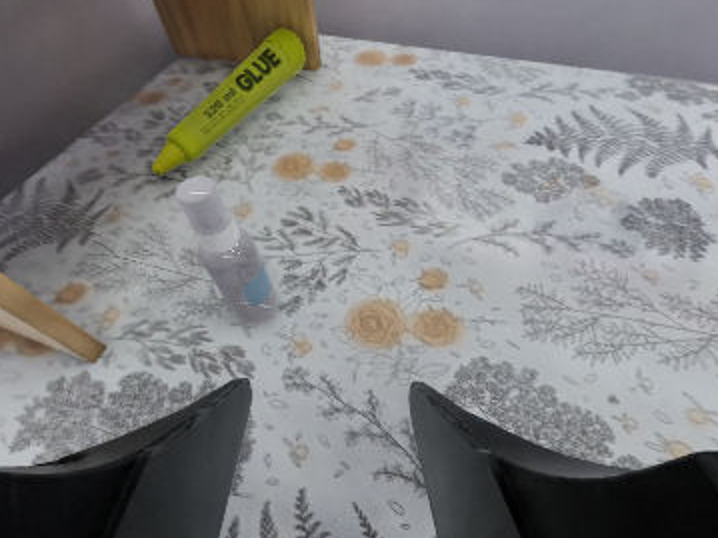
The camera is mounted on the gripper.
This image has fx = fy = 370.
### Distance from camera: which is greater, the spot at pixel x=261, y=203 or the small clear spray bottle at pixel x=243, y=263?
the spot at pixel x=261, y=203

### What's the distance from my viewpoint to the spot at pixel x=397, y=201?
32.0 cm

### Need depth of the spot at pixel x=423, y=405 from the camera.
12.3 cm

